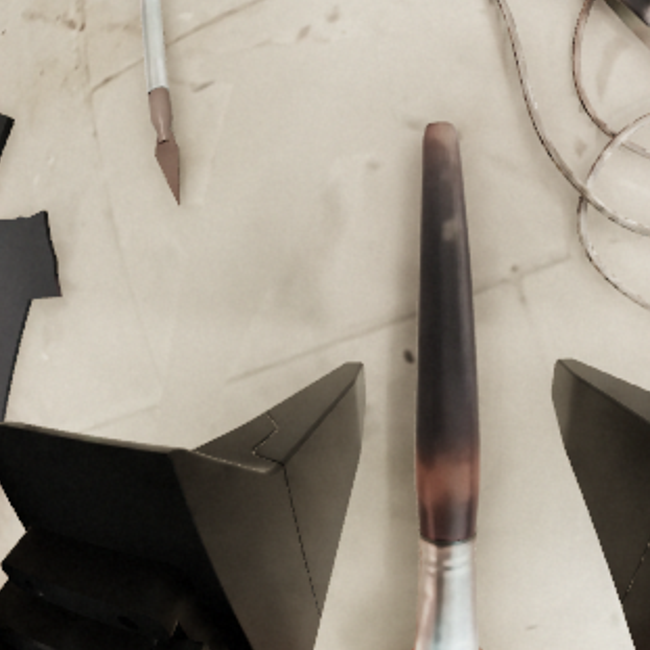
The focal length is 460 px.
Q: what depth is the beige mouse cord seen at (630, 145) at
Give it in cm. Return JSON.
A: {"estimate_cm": 10.7}
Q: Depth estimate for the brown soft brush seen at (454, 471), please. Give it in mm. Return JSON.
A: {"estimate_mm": 109}
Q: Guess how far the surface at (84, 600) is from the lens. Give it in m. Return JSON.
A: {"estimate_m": 0.039}
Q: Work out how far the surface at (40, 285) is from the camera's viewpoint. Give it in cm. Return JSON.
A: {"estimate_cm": 15.2}
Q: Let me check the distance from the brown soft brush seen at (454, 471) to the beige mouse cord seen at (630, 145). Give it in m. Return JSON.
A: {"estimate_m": 0.106}
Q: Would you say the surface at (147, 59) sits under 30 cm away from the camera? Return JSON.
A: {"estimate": true}
